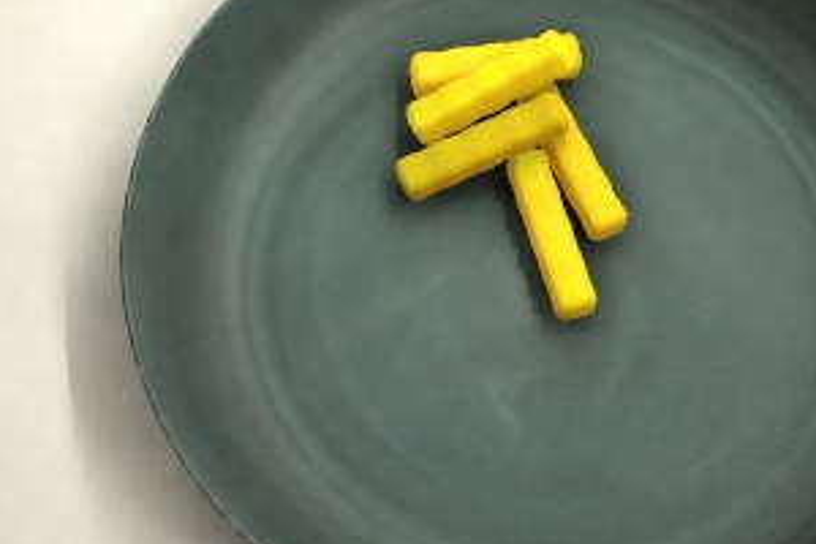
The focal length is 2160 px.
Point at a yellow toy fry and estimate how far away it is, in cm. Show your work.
Position in the image: (539, 213)
Endpoints: (523, 152), (579, 316)
Apparent span = √((579 − 523)² + (316 − 152)²) = 173 px
Actual span ≈ 5.4 cm
Depth = focal length × actual span / apparent span = 2160 × 5.4 / 173 = 67.4 cm
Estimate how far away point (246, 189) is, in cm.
66.1
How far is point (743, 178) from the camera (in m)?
0.67
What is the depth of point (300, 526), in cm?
61.0
